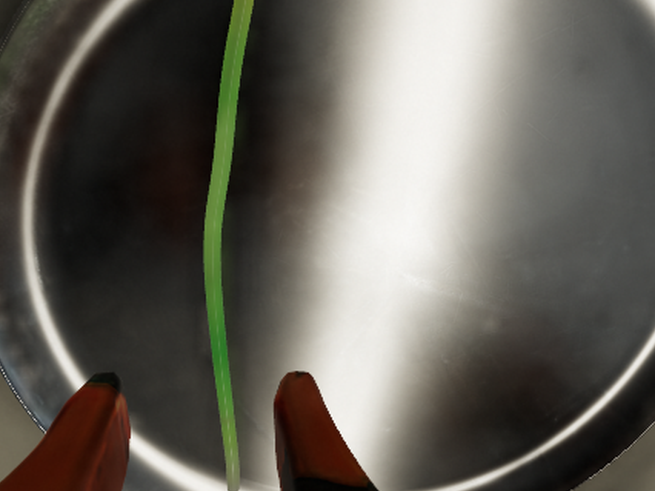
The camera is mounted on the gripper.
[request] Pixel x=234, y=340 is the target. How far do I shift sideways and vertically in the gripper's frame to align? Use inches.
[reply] Right: 0.3 inches; down: 0.8 inches
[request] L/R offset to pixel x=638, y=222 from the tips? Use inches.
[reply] Right: 5.5 inches
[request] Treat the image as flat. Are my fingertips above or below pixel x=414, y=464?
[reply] Above
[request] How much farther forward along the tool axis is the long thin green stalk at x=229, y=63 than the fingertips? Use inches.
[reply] 1.7 inches
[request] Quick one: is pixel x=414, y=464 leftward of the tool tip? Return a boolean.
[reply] False
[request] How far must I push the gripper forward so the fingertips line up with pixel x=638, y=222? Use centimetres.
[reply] 4.4 centimetres
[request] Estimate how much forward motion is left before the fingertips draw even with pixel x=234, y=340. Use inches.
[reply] 1.9 inches
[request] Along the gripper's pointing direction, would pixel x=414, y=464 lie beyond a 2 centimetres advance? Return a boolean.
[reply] True
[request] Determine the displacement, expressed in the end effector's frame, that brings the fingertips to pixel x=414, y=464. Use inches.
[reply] Right: 3.0 inches; down: 3.2 inches; forward: 1.7 inches
